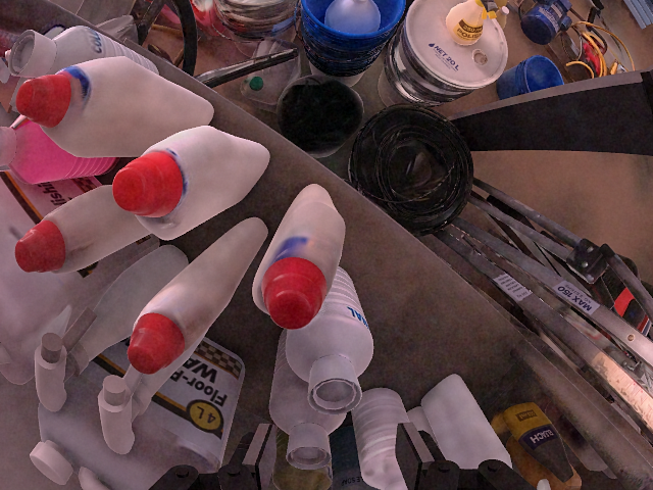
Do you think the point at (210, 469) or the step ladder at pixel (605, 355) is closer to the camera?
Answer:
the point at (210, 469)
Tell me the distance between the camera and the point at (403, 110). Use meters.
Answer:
0.91m
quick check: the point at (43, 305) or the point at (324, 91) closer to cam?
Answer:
the point at (43, 305)
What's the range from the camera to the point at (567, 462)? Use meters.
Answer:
0.34m
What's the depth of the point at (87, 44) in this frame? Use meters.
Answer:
0.18m
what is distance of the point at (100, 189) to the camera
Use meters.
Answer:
0.18m
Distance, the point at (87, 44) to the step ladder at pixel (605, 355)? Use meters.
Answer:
0.79m
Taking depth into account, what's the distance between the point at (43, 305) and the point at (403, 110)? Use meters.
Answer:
1.02m
